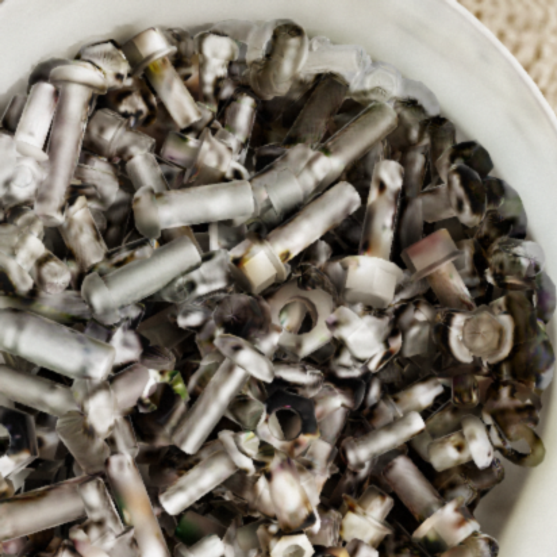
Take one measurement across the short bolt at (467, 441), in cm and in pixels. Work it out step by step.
Actual span ≈ 1.3 cm
Edge pixels: (428, 444), (491, 440)
Apparent span = √((491 − 428)² + (444 − 440)²) = 63 px
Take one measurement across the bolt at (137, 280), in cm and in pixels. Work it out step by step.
Actual span ≈ 2.4 cm
Edge pixels: (86, 306), (197, 250)
Apparent span = √((197 − 86)² + (306 − 250)²) = 124 px
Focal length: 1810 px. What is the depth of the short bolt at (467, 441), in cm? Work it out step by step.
Distance from the camera = focal length × actual span ÷ apparent span = 1810 × 1.3 ÷ 63 = 37.3 cm
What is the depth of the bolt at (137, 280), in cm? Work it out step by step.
Distance from the camera = focal length × actual span ÷ apparent span = 1810 × 2.4 ÷ 124 = 35.0 cm
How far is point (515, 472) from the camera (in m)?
0.385
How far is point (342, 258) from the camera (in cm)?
36.9
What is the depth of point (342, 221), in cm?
38.1
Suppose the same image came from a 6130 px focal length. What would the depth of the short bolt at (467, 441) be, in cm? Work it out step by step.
Distance from the camera = focal length × actual span ÷ apparent span = 6130 × 1.3 ÷ 63 = 126.5 cm
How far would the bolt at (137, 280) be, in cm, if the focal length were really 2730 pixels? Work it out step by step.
Distance from the camera = focal length × actual span ÷ apparent span = 2730 × 2.4 ÷ 124 = 52.8 cm
